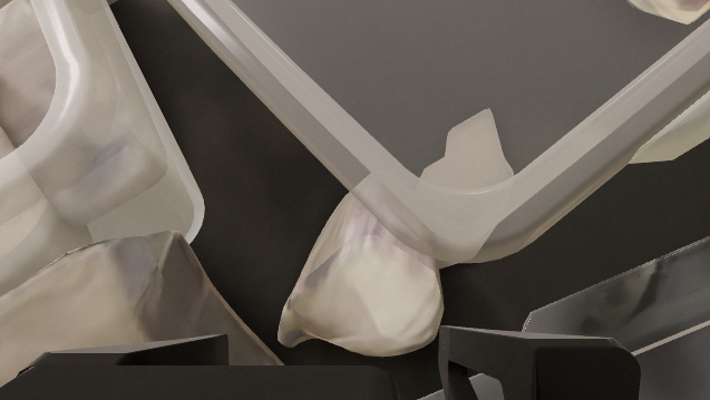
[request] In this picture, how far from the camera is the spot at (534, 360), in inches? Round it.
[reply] Its depth is about 4 inches.
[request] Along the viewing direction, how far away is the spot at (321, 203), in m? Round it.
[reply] Looks like 0.28 meters.
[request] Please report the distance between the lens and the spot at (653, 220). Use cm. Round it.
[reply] Around 24 centimeters.
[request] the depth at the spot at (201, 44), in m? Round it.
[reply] Its depth is about 0.32 meters.
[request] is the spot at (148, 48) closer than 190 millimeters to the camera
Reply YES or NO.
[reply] NO
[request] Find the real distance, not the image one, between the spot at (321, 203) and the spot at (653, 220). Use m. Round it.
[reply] Estimated: 0.16 meters.
